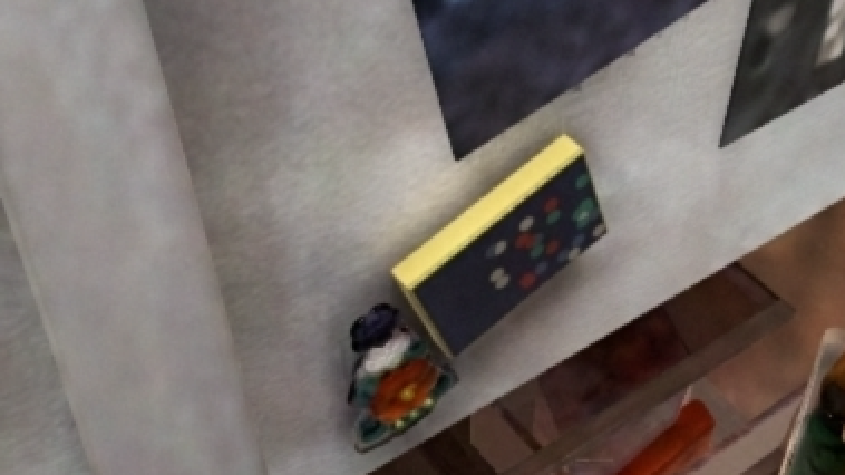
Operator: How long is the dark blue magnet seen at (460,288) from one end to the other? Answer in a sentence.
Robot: It's about 55 millimetres long.
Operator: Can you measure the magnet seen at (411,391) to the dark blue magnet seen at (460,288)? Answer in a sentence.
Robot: My estimate is 29 millimetres.
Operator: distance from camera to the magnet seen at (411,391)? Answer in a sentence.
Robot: It's 281 millimetres away.
